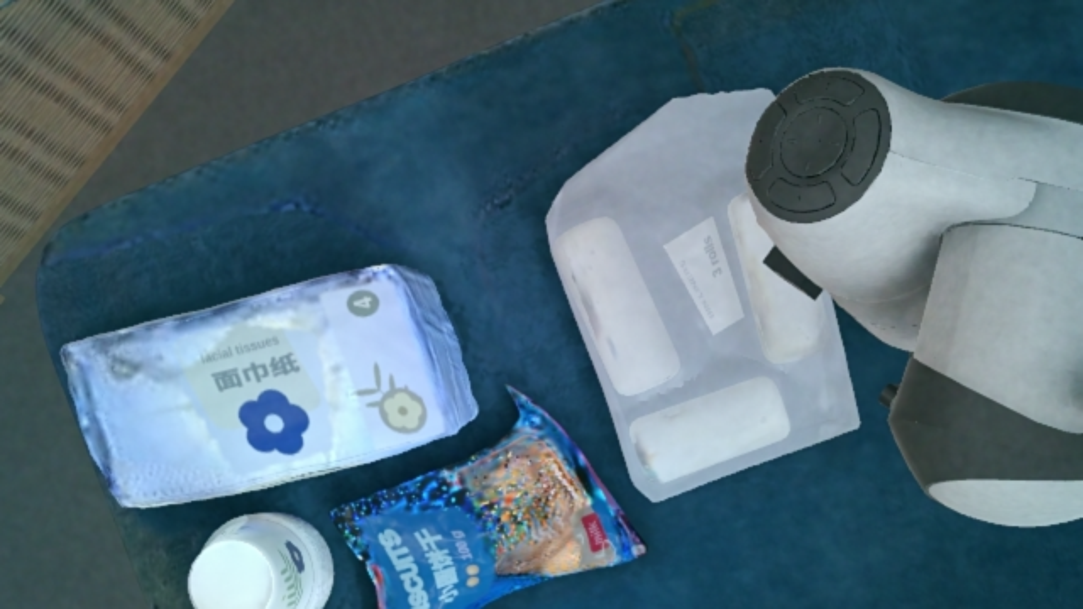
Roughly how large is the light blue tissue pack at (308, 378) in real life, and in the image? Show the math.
Real size ~ 23.0 cm
Endpoints: (84, 436), (458, 340)
Size in the image = sqrt((458 - 84)**2 + (436 - 340)**2) = 386 px
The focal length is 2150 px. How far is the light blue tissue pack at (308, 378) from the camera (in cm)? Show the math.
Depth = focal length * real size / size in the image = 2150 * 23.0 / 386 = 128.1 cm
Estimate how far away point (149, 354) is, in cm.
126.8
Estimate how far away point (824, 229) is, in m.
0.891
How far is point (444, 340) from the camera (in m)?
1.309
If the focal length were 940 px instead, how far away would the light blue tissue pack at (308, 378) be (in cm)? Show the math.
Depth = focal length * real size / size in the image = 940 * 23.0 / 386 = 56.0 cm
